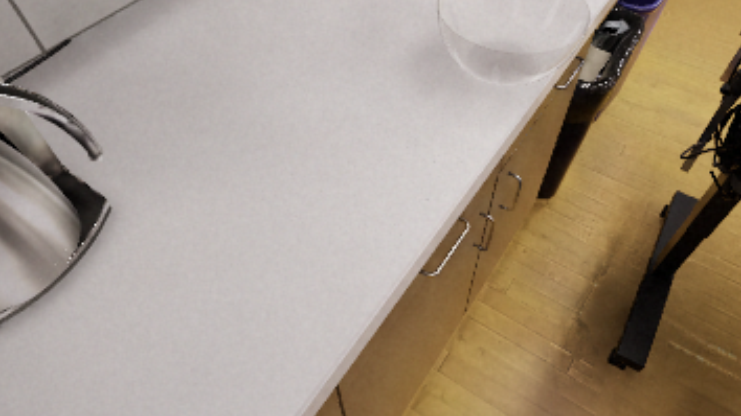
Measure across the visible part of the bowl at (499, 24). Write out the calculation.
Real size ≈ 19.9 cm
Edges: (440, 26), (587, 26)
Apparent size = 587 − 440 = 147 px
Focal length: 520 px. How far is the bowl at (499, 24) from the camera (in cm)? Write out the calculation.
Depth = focal length × real size ÷ apparent size = 520 × 19.9 ÷ 147 = 70.4 cm
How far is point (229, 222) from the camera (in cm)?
56.6
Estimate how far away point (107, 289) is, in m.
0.51
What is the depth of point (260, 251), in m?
0.54
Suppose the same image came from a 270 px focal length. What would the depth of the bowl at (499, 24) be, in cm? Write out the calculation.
Depth = focal length × real size ÷ apparent size = 270 × 19.9 ÷ 147 = 36.6 cm
